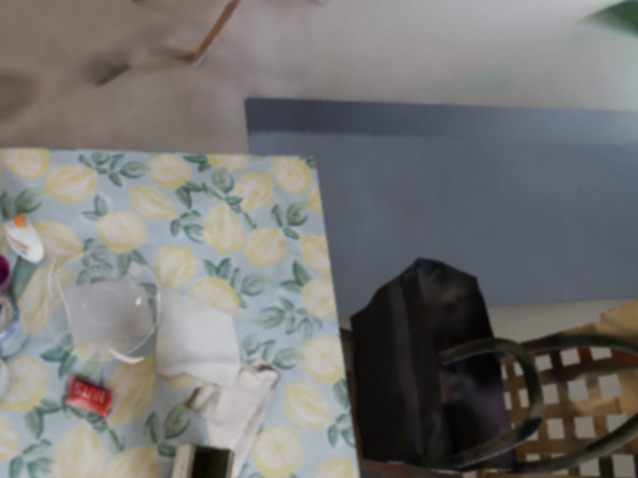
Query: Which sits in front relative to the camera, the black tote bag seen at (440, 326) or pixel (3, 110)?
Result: the black tote bag seen at (440, 326)
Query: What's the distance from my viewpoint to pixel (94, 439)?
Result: 89.5 centimetres
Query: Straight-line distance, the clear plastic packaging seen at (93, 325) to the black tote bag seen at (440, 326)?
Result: 55.3 centimetres
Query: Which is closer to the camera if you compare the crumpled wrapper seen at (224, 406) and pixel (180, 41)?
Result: the crumpled wrapper seen at (224, 406)
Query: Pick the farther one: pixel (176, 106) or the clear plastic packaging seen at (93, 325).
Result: pixel (176, 106)
